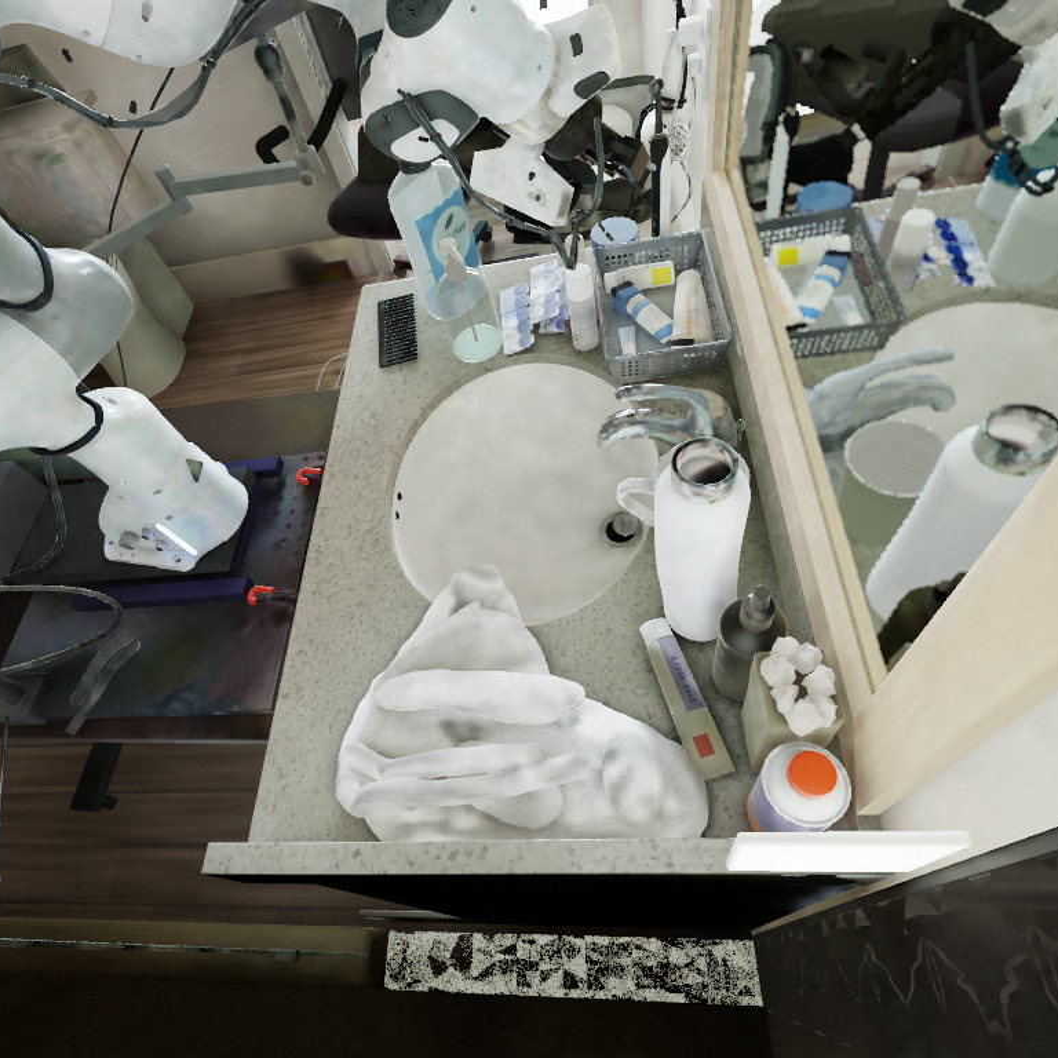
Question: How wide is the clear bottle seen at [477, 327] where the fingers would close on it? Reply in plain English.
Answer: 7.6 cm wide.

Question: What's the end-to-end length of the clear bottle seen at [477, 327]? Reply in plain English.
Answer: 17.4 cm.

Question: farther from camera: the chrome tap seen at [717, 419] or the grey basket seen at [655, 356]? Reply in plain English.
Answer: The grey basket is further away.

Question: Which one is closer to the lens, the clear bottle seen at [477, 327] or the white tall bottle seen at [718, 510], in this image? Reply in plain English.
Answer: Closer: the white tall bottle

